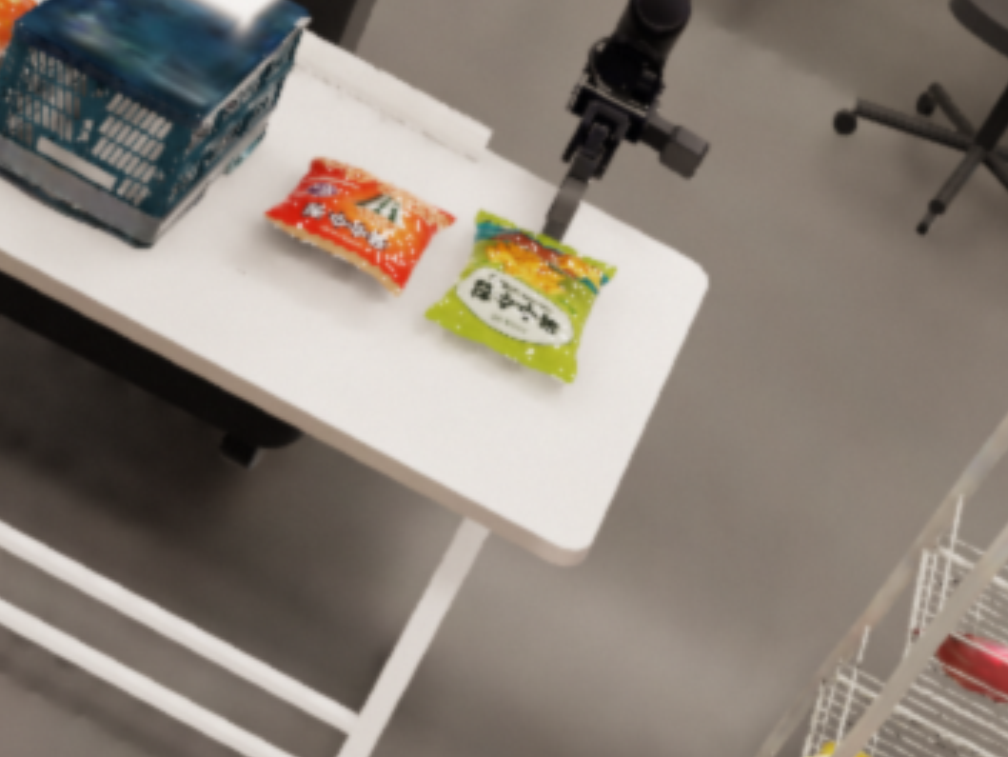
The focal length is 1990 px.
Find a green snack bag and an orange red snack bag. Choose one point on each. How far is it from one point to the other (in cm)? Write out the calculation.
Green snack bag: at (515, 295), depth ≈ 212.6 cm
Orange red snack bag: at (352, 221), depth ≈ 207.7 cm
Offset across the image ≈ 18.3 cm
Depth offset = 212.6 - 207.7 = 4.9 cm
Distance = sqrt(offset across the image^2 + depth offset^2) = sqrt(18.3^2 + 4.9^2) = 18.9 cm
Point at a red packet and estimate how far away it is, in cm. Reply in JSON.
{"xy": [989, 664], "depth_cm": 209.7}
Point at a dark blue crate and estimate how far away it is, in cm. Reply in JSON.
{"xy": [129, 4], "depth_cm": 200.0}
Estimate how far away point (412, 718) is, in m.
2.69
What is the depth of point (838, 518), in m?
3.46
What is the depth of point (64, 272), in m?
1.91
